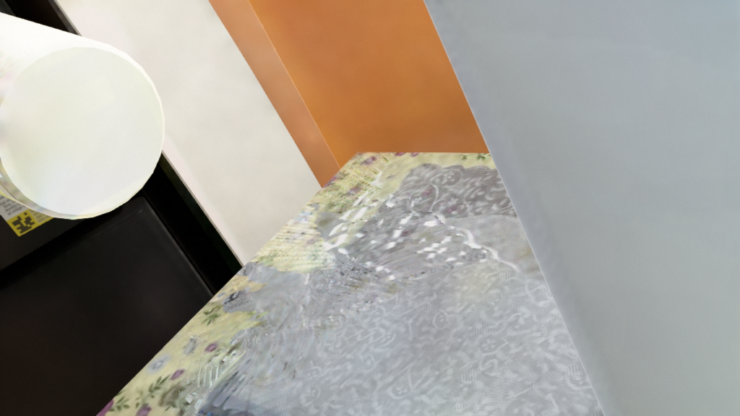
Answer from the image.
Give me the depth of the surface at x=440, y=44. Round it. Reply in plain English.

About 116 cm from the camera.

What's the range from the camera to the surface at x=3, y=129? Round it. Reply in plain English.

23 cm.

How far away from the viewer does the surface at x=46, y=188 sit? Round it. Reply in plain English.

Estimated at 24 cm.

camera to the surface at x=412, y=71 distance pls
Round it. Reply in plain English.

That's 116 cm.

